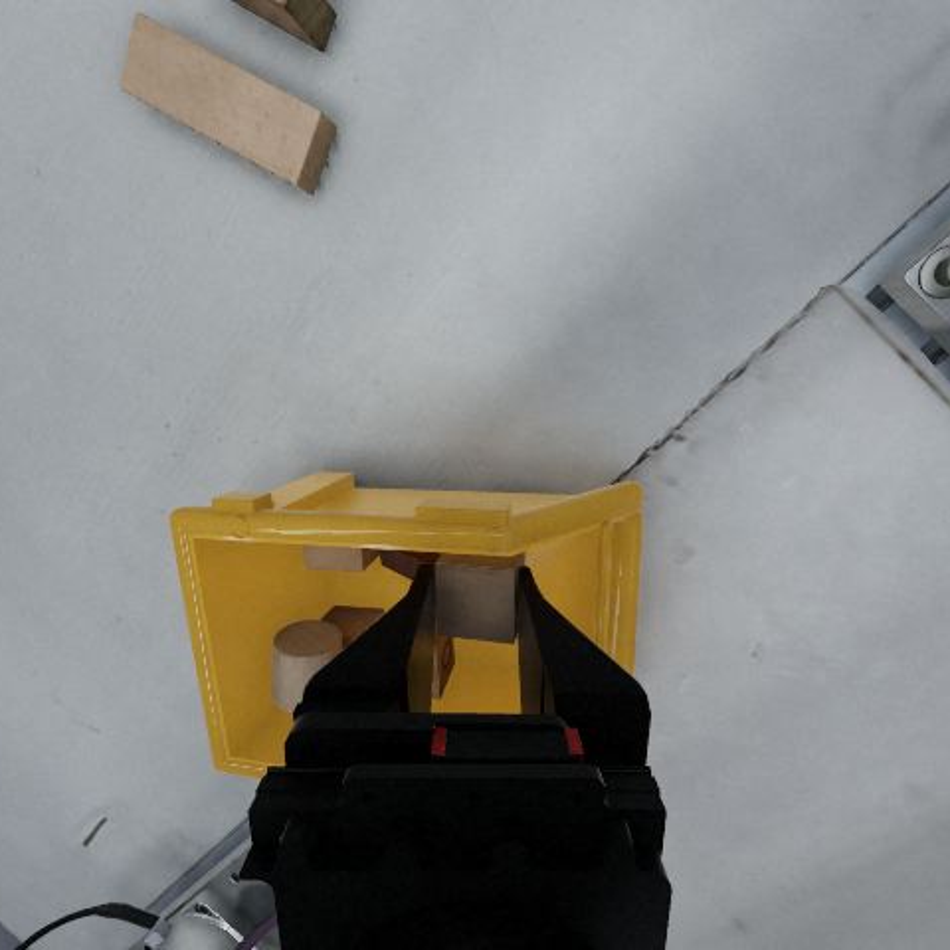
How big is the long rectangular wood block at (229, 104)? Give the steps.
True span ≈ 9.2 cm
Opposite edges: (128, 49), (326, 158)
Apparent span = √((326 - 128)² + (158 - 49)²) = 226 px
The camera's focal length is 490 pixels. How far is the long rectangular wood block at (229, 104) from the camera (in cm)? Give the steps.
Depth = focal length × true span / apparent span = 490 × 9.2 / 226 = 19.9 cm
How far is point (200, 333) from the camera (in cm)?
24.8
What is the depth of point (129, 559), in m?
0.293
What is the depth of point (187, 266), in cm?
24.1
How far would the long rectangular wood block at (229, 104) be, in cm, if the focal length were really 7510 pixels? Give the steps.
Depth = focal length × true span / apparent span = 7510 × 9.2 / 226 = 305.7 cm
